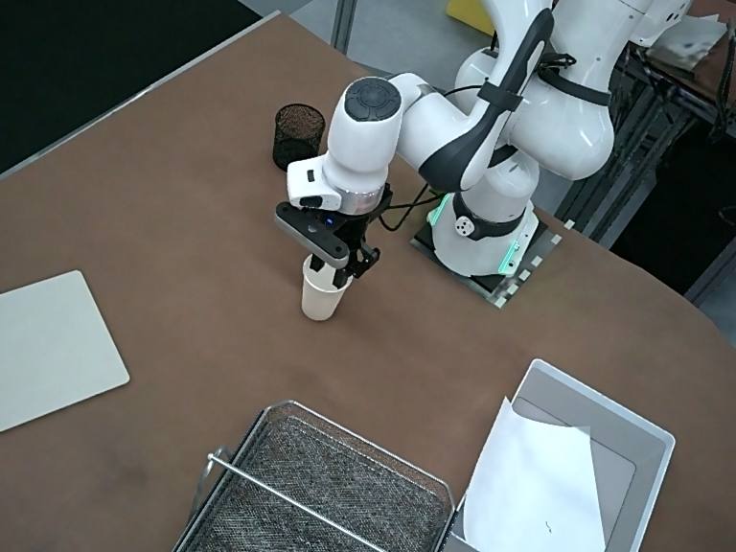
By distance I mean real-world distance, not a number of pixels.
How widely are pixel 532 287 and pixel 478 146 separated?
19.88 inches

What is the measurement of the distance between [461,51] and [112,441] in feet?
7.284

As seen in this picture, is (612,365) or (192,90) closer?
(612,365)

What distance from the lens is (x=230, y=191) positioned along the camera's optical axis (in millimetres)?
1480

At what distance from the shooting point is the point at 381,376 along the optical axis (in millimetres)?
1324

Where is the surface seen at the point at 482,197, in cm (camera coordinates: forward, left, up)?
(131.5, -18.2, 12.4)

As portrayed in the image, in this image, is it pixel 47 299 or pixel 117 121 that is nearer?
pixel 47 299

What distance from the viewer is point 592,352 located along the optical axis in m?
1.428

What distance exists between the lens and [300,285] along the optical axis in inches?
54.87

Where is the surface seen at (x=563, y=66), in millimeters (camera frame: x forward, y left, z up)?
(1139, -268, 287)

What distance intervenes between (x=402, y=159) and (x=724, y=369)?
2.289 feet

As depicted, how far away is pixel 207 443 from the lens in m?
1.207

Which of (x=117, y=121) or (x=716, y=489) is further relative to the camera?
(x=117, y=121)

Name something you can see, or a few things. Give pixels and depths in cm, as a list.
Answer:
- plastic box (633, 482): 128.3 cm
- black mesh pen holder (285, 150): 148.6 cm
- silver wire rack (258, 441): 108.4 cm

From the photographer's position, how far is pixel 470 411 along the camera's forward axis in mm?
1317

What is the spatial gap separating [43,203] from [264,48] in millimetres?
577

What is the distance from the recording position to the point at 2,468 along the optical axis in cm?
113.2

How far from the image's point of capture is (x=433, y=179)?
3.475 ft
